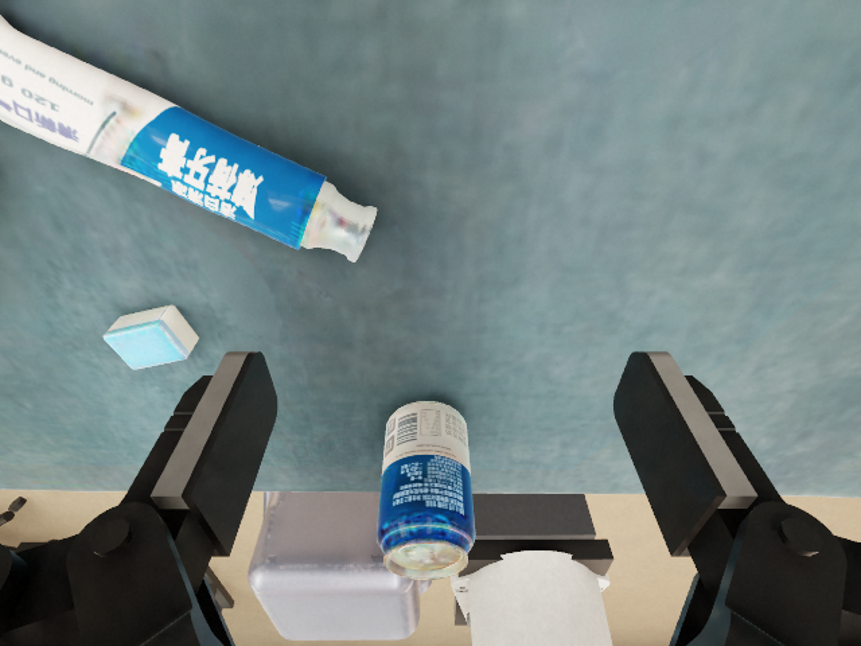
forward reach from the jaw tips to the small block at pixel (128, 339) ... 0.134 meters
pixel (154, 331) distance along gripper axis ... 0.134 meters
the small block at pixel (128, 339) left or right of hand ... left
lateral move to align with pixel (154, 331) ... left: 0.179 meters
